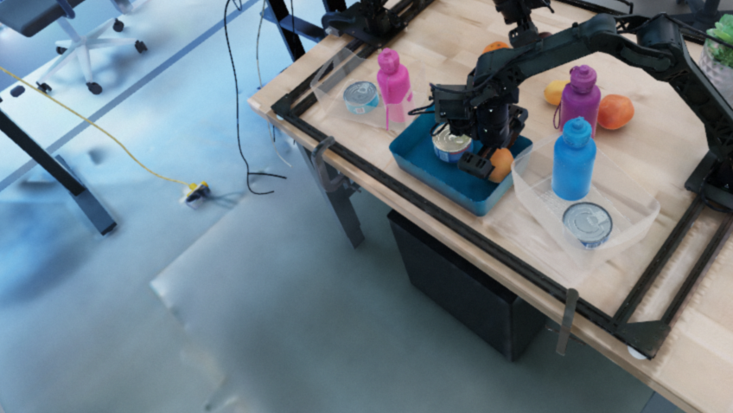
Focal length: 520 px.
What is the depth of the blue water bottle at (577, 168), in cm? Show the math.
Real size ≈ 7.0 cm
Edges: (552, 167), (592, 169)
Size in the image = sqrt((592 - 552)^2 + (169 - 167)^2) = 40 px
Distance from the camera = focal length * real size / size in the image = 520 * 7.0 / 40 = 91.0 cm
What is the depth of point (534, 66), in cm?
83.1
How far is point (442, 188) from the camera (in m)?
1.066
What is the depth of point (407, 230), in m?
1.503
